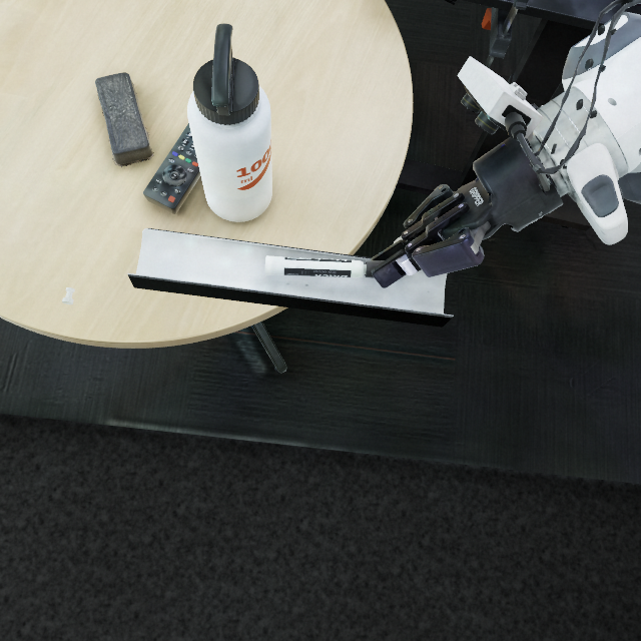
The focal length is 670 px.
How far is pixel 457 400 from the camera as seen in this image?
1.535m

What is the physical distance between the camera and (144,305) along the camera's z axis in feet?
2.812

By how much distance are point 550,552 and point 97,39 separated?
132.6cm

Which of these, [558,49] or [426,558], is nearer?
[558,49]

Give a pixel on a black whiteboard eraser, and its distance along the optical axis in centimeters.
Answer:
[122,113], 90.1 centimeters

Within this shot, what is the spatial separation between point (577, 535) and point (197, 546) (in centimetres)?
83.0

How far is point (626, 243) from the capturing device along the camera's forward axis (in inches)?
66.04

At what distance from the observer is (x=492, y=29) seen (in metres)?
0.992

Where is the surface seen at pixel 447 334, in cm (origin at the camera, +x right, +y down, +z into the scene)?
(30.1, 3.2, 157.9)

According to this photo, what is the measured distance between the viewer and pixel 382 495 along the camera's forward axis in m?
1.467

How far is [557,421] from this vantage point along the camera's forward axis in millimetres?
1536

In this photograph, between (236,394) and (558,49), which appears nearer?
(558,49)

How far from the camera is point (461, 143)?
5.675 ft

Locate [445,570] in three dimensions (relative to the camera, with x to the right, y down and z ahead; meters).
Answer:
(0.268, 0.537, 1.430)

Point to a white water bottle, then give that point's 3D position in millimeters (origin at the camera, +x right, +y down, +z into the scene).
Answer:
(232, 157), at (-97, -180, 734)

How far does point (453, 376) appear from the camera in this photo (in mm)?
1551

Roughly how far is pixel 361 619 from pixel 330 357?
0.565m

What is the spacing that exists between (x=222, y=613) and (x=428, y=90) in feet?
4.493

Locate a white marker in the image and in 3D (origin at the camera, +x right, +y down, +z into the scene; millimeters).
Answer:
[308, 266], at (-11, -50, 625)
